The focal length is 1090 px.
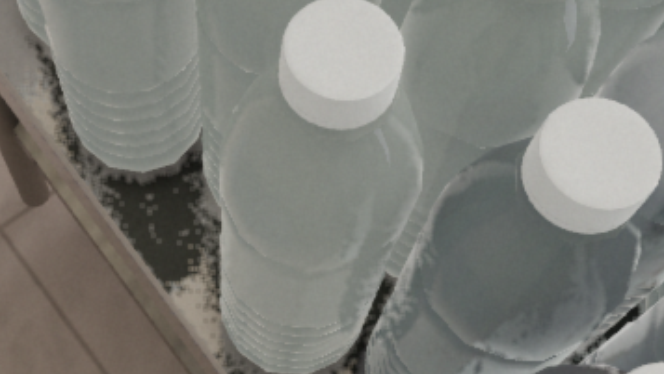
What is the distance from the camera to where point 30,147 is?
47.29 inches

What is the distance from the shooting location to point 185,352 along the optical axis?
1126mm

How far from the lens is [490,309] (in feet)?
0.919

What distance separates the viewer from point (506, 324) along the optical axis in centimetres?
28.3

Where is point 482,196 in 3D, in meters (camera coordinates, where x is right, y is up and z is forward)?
(0.037, -0.002, 0.274)

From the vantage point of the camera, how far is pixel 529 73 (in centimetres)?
29.8

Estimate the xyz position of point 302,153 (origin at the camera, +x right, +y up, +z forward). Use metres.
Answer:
(-0.007, 0.008, 0.269)

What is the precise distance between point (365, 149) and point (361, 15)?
34mm

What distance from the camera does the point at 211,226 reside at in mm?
454

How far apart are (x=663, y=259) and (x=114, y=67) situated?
0.191 metres

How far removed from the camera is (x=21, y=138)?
1.205 metres

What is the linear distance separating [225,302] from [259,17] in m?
0.130

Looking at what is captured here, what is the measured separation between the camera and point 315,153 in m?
0.268

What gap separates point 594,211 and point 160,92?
0.657ft

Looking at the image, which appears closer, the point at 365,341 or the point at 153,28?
the point at 153,28

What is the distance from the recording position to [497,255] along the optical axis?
269mm

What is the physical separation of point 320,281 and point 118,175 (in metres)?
0.170

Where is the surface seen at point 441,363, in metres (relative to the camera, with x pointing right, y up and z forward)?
(0.033, -0.053, 0.328)

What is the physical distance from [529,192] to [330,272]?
0.078 meters
